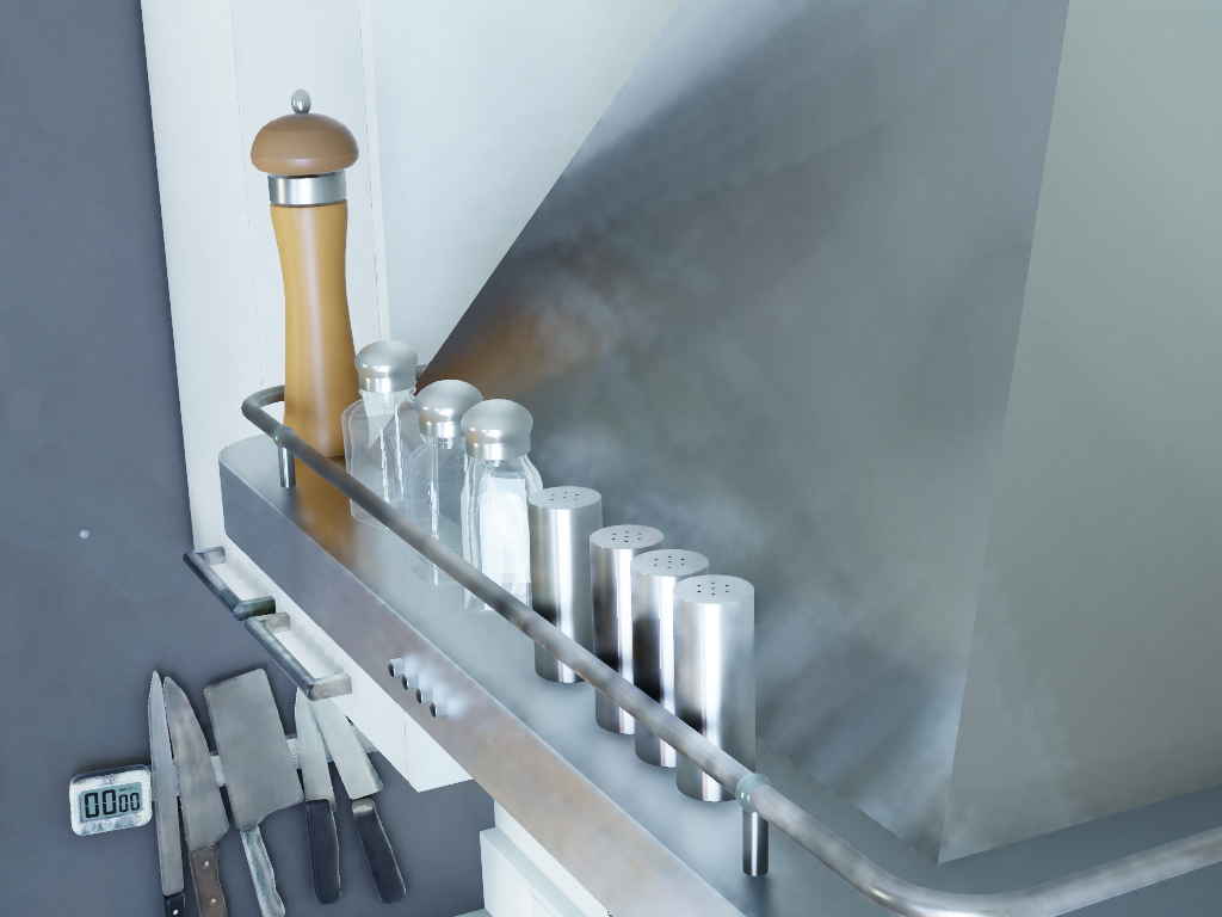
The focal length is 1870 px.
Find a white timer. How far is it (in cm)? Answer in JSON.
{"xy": [116, 795], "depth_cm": 191.6}
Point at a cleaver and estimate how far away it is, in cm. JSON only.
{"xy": [234, 708], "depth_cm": 197.5}
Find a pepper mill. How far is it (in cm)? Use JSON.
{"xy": [303, 192], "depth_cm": 111.3}
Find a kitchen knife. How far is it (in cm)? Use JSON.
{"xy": [322, 851], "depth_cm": 206.0}
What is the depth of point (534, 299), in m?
1.050
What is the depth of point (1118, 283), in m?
0.746
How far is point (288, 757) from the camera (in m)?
2.019
